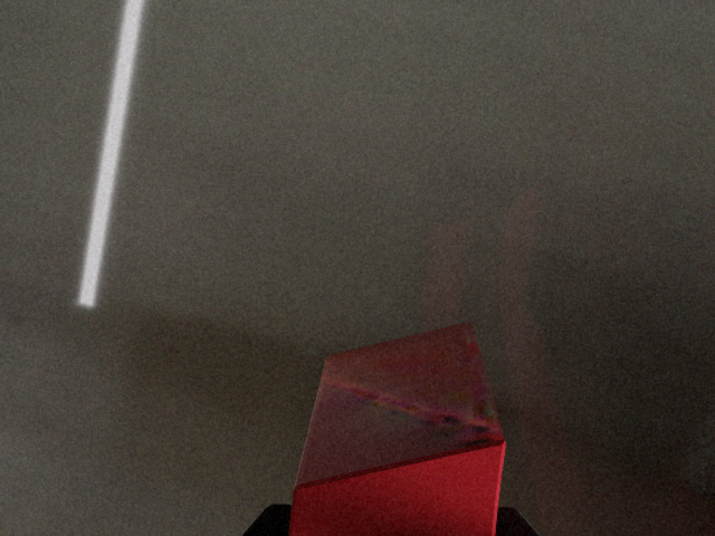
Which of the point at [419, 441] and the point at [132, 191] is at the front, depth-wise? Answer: point at [419, 441]
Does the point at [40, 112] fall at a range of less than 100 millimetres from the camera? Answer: No.
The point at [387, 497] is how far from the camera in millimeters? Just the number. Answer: 88
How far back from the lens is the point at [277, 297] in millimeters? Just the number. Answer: 184
